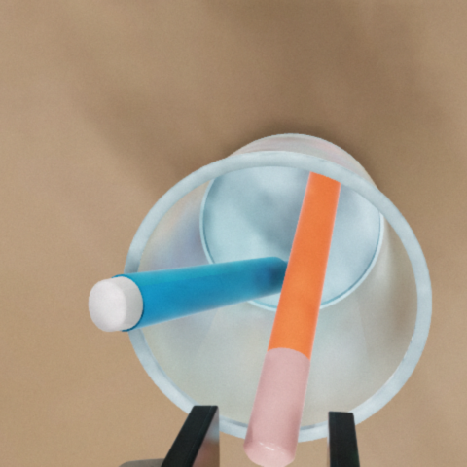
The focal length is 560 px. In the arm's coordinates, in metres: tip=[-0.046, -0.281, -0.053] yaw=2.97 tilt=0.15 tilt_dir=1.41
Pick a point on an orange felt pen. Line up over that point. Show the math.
Orange felt pen: at (302, 302)
Going straight down, the gripper lands at: (274, 431)
Offset right in the picture ≈ 0.007 m
Offset up in the picture ≈ 0.027 m
Picture right, in the arm's axes = (cos(yaw), sin(yaw)) = (cos(2.97), sin(2.97)) = (-0.985, 0.171)
Picture up, in the arm's axes = (-sin(yaw), cos(yaw)) = (-0.171, -0.985)
Move = offset right × picture right + offset up × picture up = 0.007 × (-0.985, 0.171) + 0.027 × (-0.171, -0.985) = (-0.012, -0.025) m
New position = tip + move = (-0.046, -0.281) + (-0.012, -0.025) = (-0.058, -0.306) m
Length of the move = √((-0.012)² + (-0.025)²) = 0.028 m
Lined up before the move (within 0.02 m)? 0.028 ≥ 0.02, so no
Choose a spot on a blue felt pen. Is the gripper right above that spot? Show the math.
Blue felt pen: at (248, 281)
Going straight down, the gripper lands at: (274, 431)
Offset right in the picture ≈ -0.012 m
Offset up in the picture ≈ 0.032 m
Picture right, in the arm's axes = (cos(yaw), sin(yaw)) = (cos(2.97), sin(2.97)) = (-0.985, 0.171)
Picture up, in the arm's axes = (-sin(yaw), cos(yaw)) = (-0.171, -0.985)
Move = offset right × picture right + offset up × picture up = -0.012 × (-0.985, 0.171) + 0.032 × (-0.171, -0.985) = (0.006, -0.034) m
New position = tip + move = (-0.046, -0.281) + (0.006, -0.034) = (-0.040, -0.315) m
Length of the move = √(0.006² + (-0.034)²) = 0.035 m
Lined up (within 0.02 m)? 0.035 ≥ 0.02, so no
